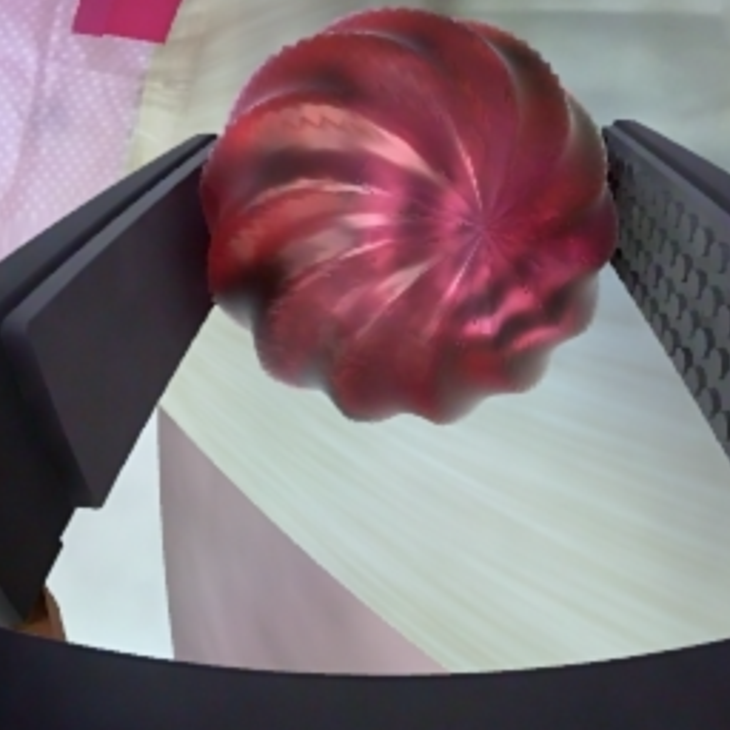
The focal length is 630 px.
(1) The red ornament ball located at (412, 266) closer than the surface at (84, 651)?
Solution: No
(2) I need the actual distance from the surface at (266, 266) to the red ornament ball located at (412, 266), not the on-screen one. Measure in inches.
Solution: 0.7 in
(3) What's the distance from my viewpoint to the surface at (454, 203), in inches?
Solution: 2.4 in
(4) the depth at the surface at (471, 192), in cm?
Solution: 6.2 cm
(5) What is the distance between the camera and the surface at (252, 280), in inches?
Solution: 2.9 in
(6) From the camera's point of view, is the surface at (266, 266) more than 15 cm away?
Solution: No
